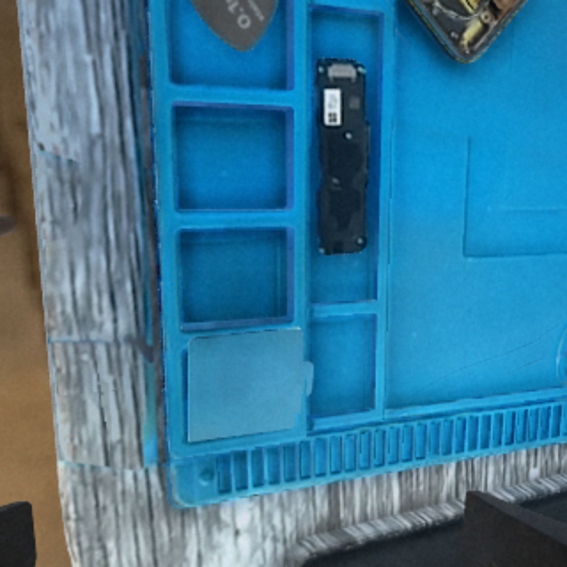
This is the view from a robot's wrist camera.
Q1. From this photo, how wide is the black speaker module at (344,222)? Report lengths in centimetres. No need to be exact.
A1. about 2 cm

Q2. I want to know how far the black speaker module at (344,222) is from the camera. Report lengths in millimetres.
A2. about 199 mm

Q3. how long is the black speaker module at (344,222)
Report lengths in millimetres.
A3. about 69 mm

